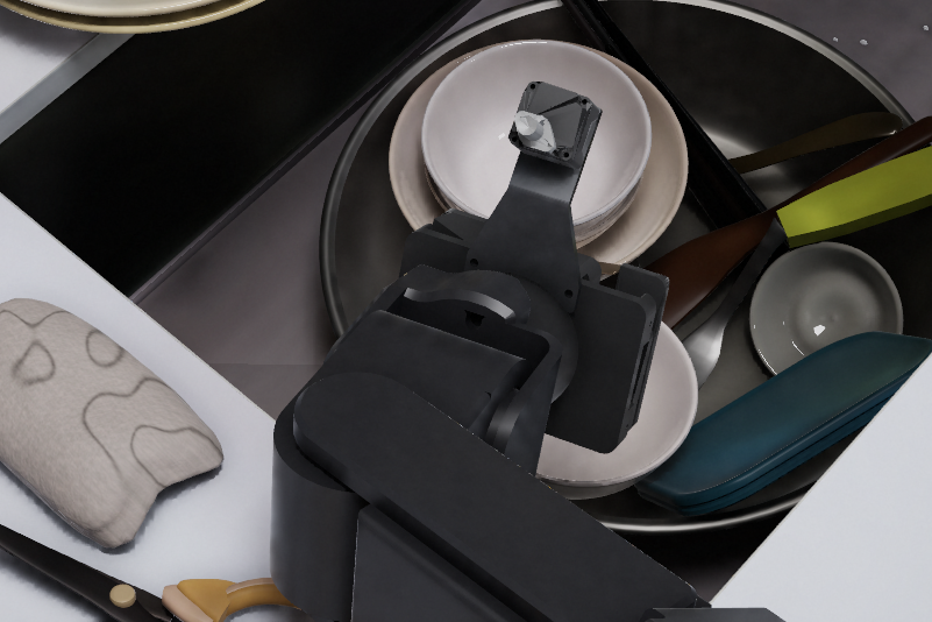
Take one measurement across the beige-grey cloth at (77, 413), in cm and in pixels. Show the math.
Physical size ~ 6.5 cm
Edges: (18, 477), (132, 355)
Apparent size = sqrt((132 - 18)**2 + (477 - 355)**2) = 167 px
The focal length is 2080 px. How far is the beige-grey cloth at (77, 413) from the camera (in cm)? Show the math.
Depth = focal length * physical size / apparent size = 2080 * 6.5 / 167 = 81.0 cm
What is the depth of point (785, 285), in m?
1.036
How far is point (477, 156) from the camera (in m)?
1.070
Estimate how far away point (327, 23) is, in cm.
107.3
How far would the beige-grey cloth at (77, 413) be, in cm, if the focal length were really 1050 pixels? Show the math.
Depth = focal length * physical size / apparent size = 1050 * 6.5 / 167 = 40.9 cm
